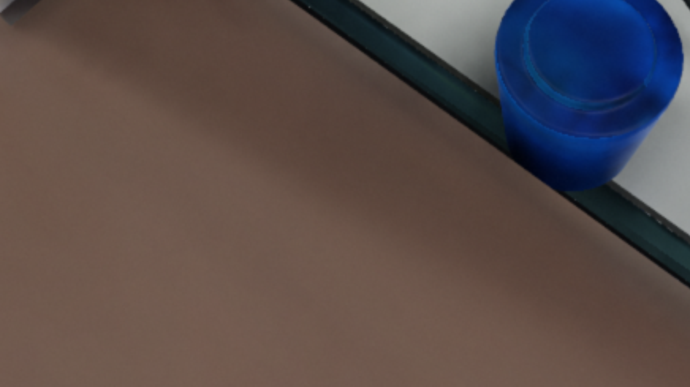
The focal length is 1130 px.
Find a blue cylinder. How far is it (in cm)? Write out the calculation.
Position in the image: (576, 90)
Edges: (501, 19), (651, 128)
Size in pixels = sqrt((651 - 501)^2 + (128 - 19)^2) = 185 px
Actual size ≈ 3.5 cm
Depth = focal length * actual size / size in pixels = 1130 * 3.5 / 185 = 21.4 cm
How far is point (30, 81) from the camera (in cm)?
21.6
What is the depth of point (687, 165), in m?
0.238
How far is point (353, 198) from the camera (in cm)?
20.7
